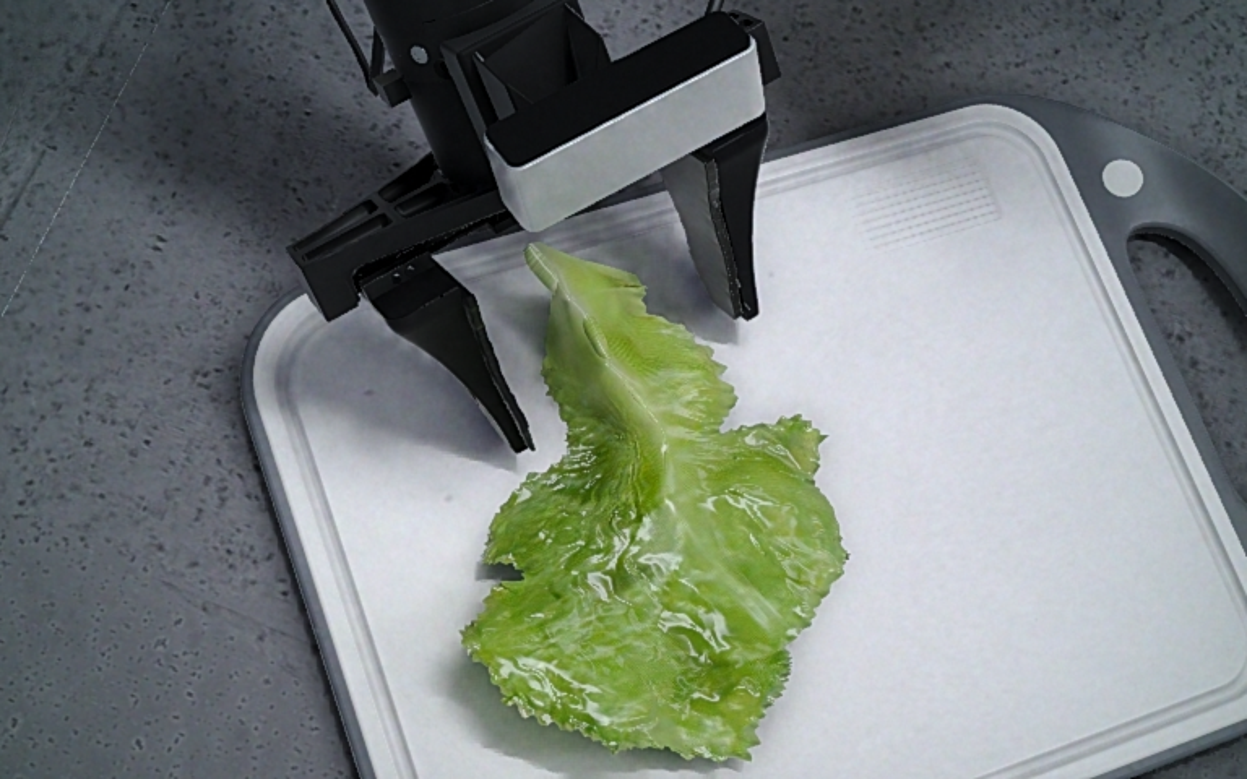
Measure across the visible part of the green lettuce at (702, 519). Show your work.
True size ≈ 10.5 cm
Edges: (519, 488), (840, 543)
Apparent size = √((840 - 519)² + (543 - 488)²) = 326 px
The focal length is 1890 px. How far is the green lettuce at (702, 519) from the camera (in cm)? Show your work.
Depth = focal length · true size / apparent size = 1890 · 10.5 / 326 = 60.9 cm
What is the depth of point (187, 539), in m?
0.59
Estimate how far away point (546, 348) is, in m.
0.61
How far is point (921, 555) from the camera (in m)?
0.61
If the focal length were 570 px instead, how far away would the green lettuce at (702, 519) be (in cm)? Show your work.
Depth = focal length · true size / apparent size = 570 · 10.5 / 326 = 18.4 cm
